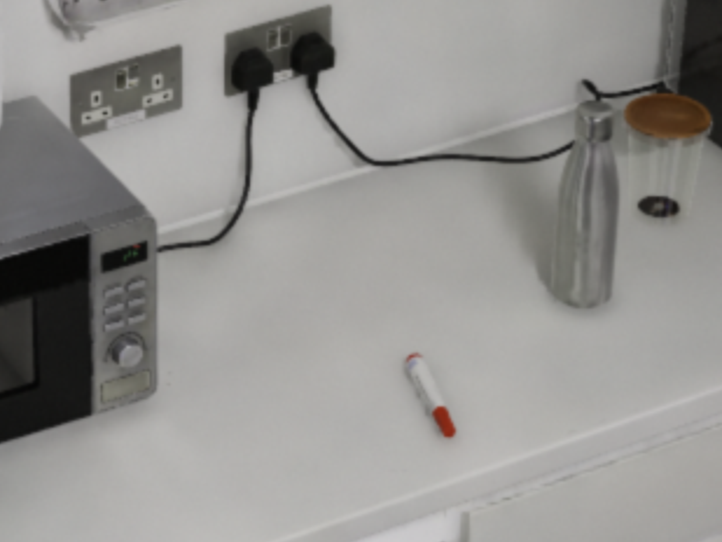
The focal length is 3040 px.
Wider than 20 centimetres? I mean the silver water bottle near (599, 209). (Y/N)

N

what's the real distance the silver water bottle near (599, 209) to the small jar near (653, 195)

22 centimetres

